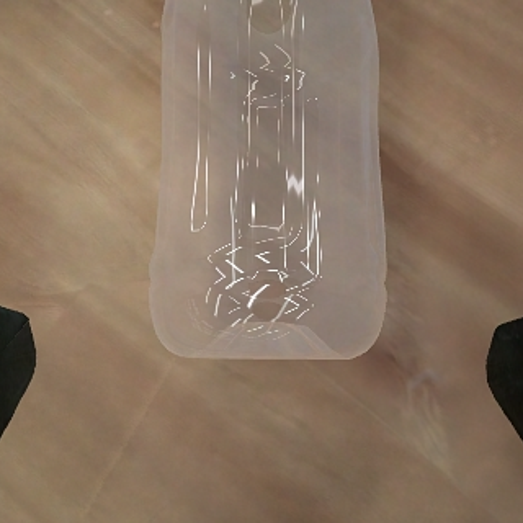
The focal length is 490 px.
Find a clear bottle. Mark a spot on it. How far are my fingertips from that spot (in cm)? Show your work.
Where the fingertips would meet: at (259, 304), depth ≈ 9.5 cm
Clear bottle: at (270, 252), depth ≈ 10.2 cm
Forward = object depth − fingertip depth = 10.2 − 9.5 = 0.7 cm
Right of the fingertips ≈ 0.2 cm
Down from the fingertips ≈ -1.0 cm
Total distance = √(forward² + right² + down²) = √(0.7² + 0.2² + (-1.0)²) = 1.2 cm
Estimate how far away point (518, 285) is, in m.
0.158
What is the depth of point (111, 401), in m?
0.157
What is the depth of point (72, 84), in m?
0.180
